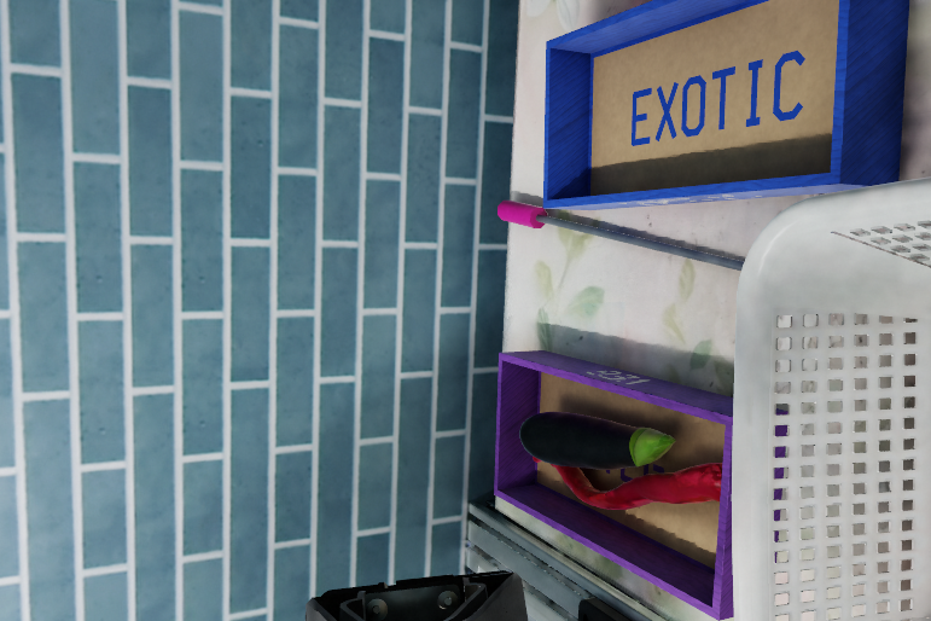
1. How wide do my fingers need to spread to hold the black long food at (554, 447) in cm? Just the number.
3.8
2. For my depth test, please say which of the rod at (536, 219) and the red chili pepper at (653, 488) is the farther object.
rod
3. I want to know how far the black long food at (554, 447) is from the camera. [cm] Just the number.
66.9
4. how far apart the red chili pepper at (653, 488) and the black long food at (554, 447)
[cm] Just the number.
9.6
